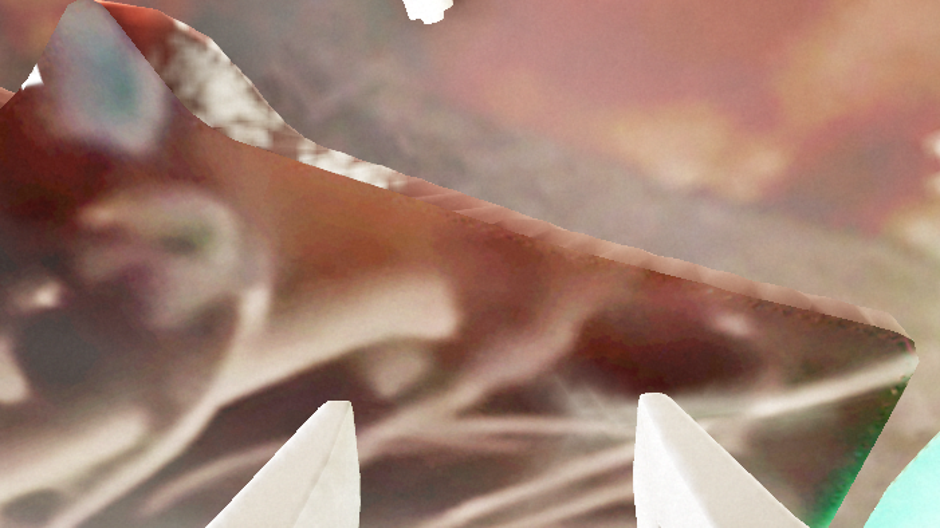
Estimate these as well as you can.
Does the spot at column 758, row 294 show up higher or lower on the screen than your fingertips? Higher.
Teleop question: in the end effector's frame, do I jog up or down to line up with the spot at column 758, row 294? Down.
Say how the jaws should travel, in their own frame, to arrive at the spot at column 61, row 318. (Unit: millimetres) Left 67 mm, down 11 mm, forward 41 mm.
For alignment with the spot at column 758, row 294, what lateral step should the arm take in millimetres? Right 43 mm.
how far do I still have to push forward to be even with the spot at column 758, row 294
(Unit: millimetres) 44 mm.
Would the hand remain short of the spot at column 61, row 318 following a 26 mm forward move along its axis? Yes.
